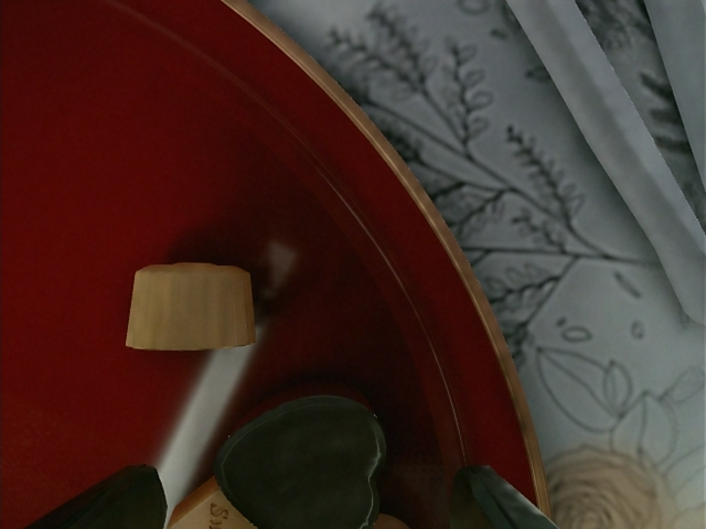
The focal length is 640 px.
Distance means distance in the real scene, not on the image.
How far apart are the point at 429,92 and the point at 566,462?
0.301 ft

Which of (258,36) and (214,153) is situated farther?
(214,153)

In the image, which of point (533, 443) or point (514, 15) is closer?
point (533, 443)

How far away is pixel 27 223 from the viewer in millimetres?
141

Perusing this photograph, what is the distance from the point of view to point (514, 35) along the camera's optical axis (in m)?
0.141

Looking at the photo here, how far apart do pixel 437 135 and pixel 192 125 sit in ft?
0.177

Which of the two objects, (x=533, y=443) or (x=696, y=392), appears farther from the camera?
(x=696, y=392)

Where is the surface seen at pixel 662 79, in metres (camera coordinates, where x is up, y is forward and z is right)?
(0.041, 0.143, 0.069)

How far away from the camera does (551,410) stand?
5.91 inches

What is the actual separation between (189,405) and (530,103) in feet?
0.336

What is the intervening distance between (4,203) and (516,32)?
0.388ft

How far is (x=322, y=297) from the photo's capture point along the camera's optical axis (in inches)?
5.63

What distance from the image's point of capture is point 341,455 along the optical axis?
0.129 meters

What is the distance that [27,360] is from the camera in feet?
0.471

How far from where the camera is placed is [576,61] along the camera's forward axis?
120mm

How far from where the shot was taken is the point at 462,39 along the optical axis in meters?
0.141

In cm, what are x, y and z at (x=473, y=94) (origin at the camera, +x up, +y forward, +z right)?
(3.8, 14.3, 2.7)
